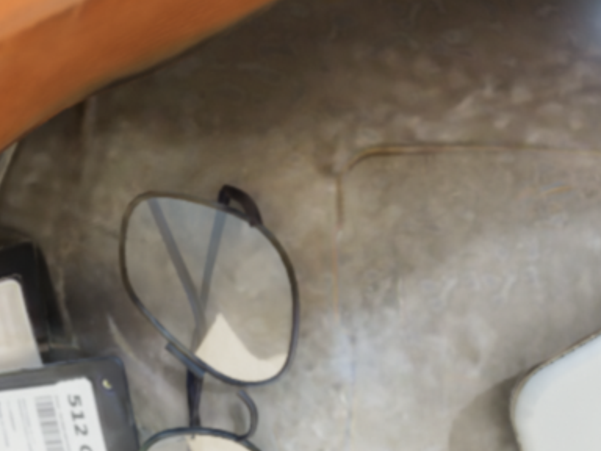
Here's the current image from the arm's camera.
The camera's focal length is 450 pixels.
Judging by depth only, is pixel [532, 378] nearer to the viewer than pixel [485, 318]?
[a] Yes
[b] No
a
what's the real distance pixel [348, 163] to pixel [94, 135]
[a] 17 inches
[b] 6 inches
[c] 4 inches
[d] 10 inches
c
Tell me the distance from the camera to pixel [348, 163].
[a] 12 inches
[b] 6 inches
[c] 3 inches
b
